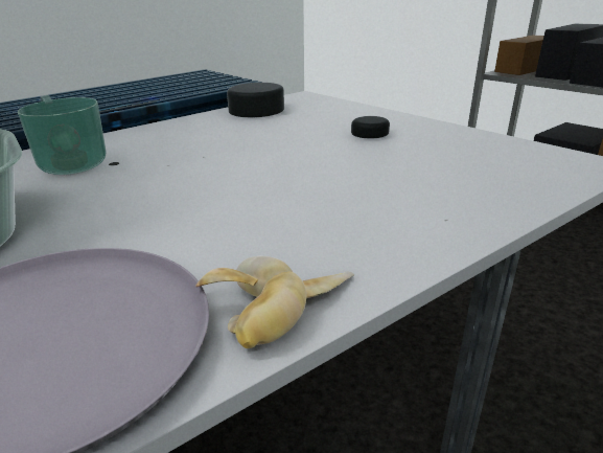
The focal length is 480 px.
What's the camera's distance to the black cylinder located at (273, 103)? Measure in inches. Answer: 40.1 in
Looking at this photo, is the banana located at (272, 276) farther from the camera than the surface at (404, 450)? True or false? Answer: false
how far is it the banana located at (272, 276) to the purple plate located at (48, 324)
Measure in inches. Answer: 7.9 in
I'm wondering how far the black cylinder located at (273, 103) is from the green cup located at (59, 143). Measure in inches. Answer: 18.1 in
I want to know how far the purple plate located at (48, 324) is from the camera. Measure in inches. Answer: 15.7 in
